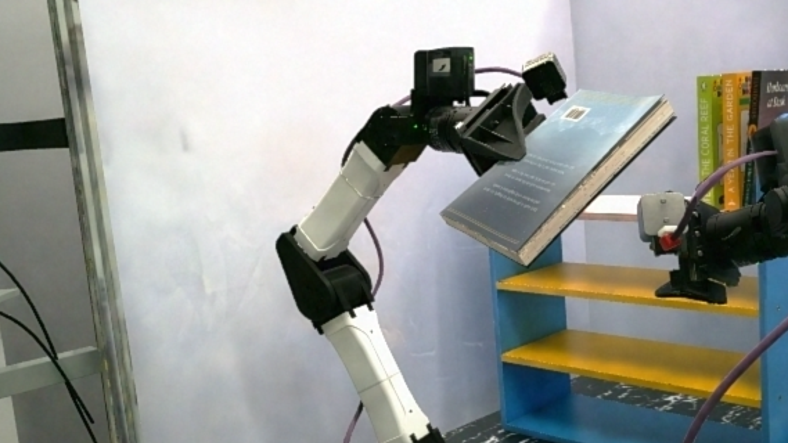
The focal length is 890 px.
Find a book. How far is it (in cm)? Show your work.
Position in the image: (562, 159)
Edge pixels: (482, 242), (629, 95)
Size in pixels = √((629 - 482)² + (242 - 95)²) = 208 px
True size ≈ 21.5 cm
Depth = focal length · true size / size in pixels = 890 · 21.5 / 208 = 92.0 cm
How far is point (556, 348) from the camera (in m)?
1.597
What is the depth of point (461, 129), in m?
0.962
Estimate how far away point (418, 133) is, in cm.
107.4
